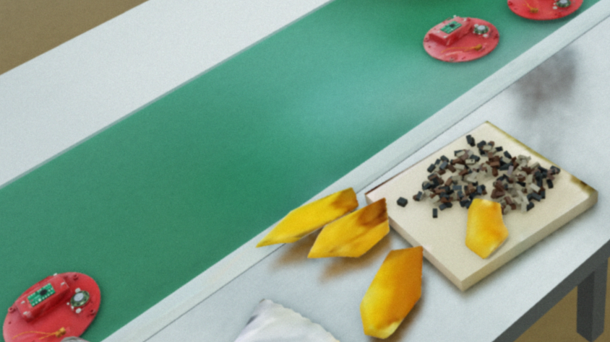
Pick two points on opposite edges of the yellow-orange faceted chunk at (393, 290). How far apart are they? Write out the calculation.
True size: about 5.7 cm
Edges: (373, 278), (415, 303)
Size in pixels = sqrt((415 - 373)^2 + (303 - 278)^2) = 49 px
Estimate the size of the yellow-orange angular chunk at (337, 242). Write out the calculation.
True size: about 11.5 cm
Edges: (307, 258), (388, 218)
Size in pixels = sqrt((388 - 307)^2 + (258 - 218)^2) = 90 px
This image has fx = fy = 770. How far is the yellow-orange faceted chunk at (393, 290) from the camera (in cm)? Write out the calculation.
Depth = focal length * true size / size in pixels = 770 * 5.7 / 49 = 89.6 cm
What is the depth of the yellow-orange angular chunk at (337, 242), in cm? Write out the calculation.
Depth = focal length * true size / size in pixels = 770 * 11.5 / 90 = 98.4 cm
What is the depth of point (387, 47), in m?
1.319
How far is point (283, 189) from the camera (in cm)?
109.6
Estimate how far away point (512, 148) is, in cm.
104.3
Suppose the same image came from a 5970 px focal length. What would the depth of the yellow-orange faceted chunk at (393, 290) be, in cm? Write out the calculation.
Depth = focal length * true size / size in pixels = 5970 * 5.7 / 49 = 694.5 cm
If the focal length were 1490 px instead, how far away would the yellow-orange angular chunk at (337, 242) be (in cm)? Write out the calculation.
Depth = focal length * true size / size in pixels = 1490 * 11.5 / 90 = 190.4 cm
